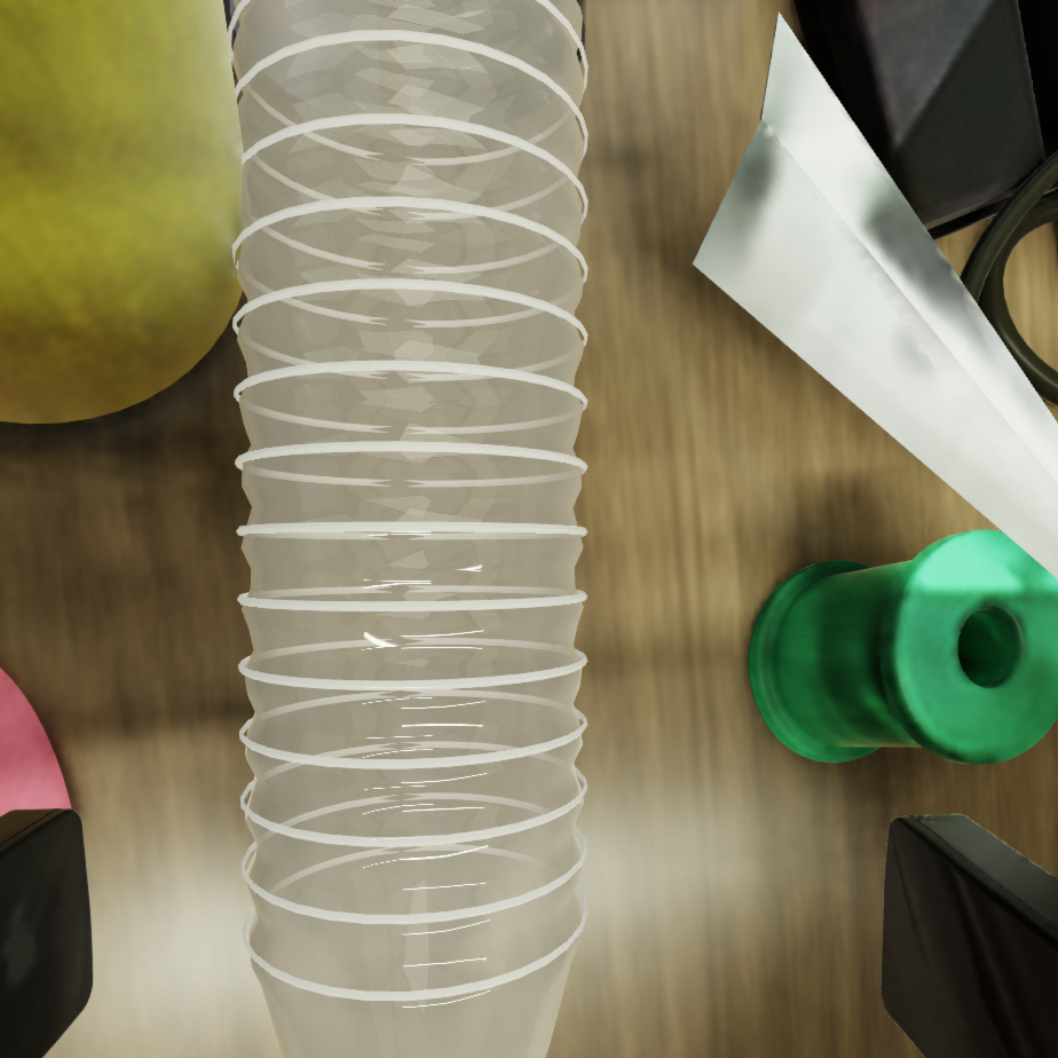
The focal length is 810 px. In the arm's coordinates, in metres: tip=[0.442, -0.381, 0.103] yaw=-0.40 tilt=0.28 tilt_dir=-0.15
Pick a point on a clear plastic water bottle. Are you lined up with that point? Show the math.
Clear plastic water bottle: at (369, 368)
Spot straight below the gripper: (458, 797)
Gap right in the image ≈ -0.013 m
Gap up in the image ≈ 0.063 m
Image right, in the arm's axes = (cos(yaw), sin(yaw)) = (cos(-0.40), sin(-0.40)) = (0.921, -0.389)
Image up, in the arm's axes = (-sin(yaw), cos(yaw)) = (0.389, 0.921)
Move = gap right * image right + gap up * image up = -0.013 * (0.921, -0.389) + 0.063 * (0.389, 0.921) = (0.013, 0.063) m
Target = tip + move = (0.442, -0.381) + (0.013, 0.063) = (0.455, -0.318) m
Distance to move = sqrt(0.013^2 + 0.063^2) = 0.064 m
Lined up (within 0.02 m)? 0.064 >= 0.02, so no
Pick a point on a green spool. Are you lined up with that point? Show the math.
Green spool: at (965, 639)
Spot straight below the gripper: (458, 797)
Gap right in the image ≈ 0.123 m
Gap up in the image ≈ 0.017 m
Image right, in the arm's axes = (cos(yaw), sin(yaw)) = (cos(-0.40), sin(-0.40)) = (0.921, -0.389)
Image up, in the arm's axes = (-sin(yaw), cos(yaw)) = (0.389, 0.921)
Move = gap right * image right + gap up * image up = 0.123 * (0.921, -0.389) + 0.017 * (0.389, 0.921) = (0.120, -0.032) m
Target = tip + move = (0.442, -0.381) + (0.120, -0.032) = (0.562, -0.413) m
Distance to move = sqrt(0.120^2 + (-0.032)^2) = 0.124 m
Lined up (within 0.02 m)? 0.124 >= 0.02, so no
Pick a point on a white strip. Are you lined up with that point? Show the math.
White strip: at (863, 278)
Spot straight below the gripper: (458, 797)
Gap right in the image ≈ 0.077 m
Gap up in the image ≈ 0.087 m
Image right, in the arm's axes = (cos(yaw), sin(yaw)) = (cos(-0.40), sin(-0.40)) = (0.921, -0.389)
Image up, in the arm's axes = (-sin(yaw), cos(yaw)) = (0.389, 0.921)
Move = gap right * image right + gap up * image up = 0.077 * (0.921, -0.389) + 0.087 * (0.389, 0.921) = (0.105, 0.050) m
Target = tip + move = (0.442, -0.381) + (0.105, 0.050) = (0.547, -0.331) m
Distance to move = sqrt(0.105^2 + 0.050^2) = 0.116 m
Lined up (within 0.02 m)? 0.116 >= 0.02, so no
